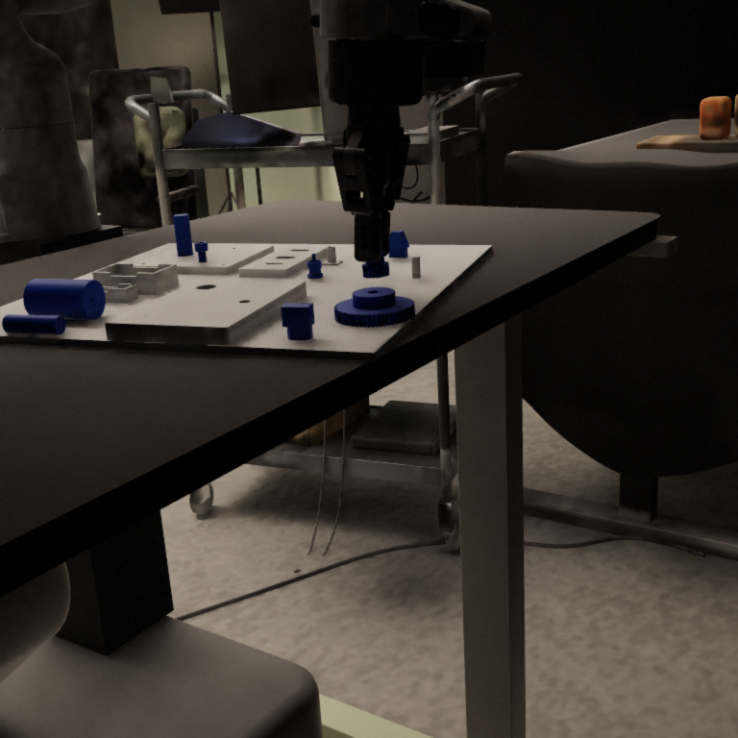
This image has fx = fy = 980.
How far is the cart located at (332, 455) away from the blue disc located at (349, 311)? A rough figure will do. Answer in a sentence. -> From the cart located at (332, 455) to the blue disc located at (349, 311) it is 170 centimeters.
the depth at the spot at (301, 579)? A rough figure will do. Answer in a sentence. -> Seen from the camera, the spot at (301, 579) lies at a depth of 226 centimeters.
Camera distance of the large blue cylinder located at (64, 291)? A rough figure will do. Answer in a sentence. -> From the look of it, the large blue cylinder located at (64, 291) is 80 centimeters from the camera.
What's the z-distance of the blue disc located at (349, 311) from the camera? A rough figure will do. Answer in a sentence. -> Looking through the camera, the blue disc located at (349, 311) is about 75 centimeters away.
